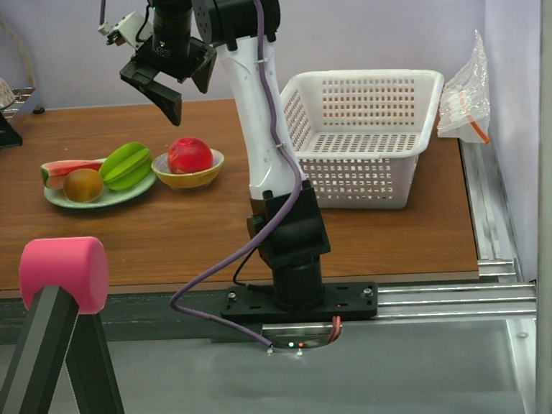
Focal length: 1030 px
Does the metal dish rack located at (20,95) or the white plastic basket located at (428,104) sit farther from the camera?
My answer is the metal dish rack.
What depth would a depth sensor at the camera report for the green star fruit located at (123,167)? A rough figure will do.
Approximately 167 cm.
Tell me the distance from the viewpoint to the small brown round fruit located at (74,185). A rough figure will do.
Its depth is about 163 cm.
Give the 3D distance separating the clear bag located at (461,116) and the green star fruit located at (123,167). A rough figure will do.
I get 59 cm.
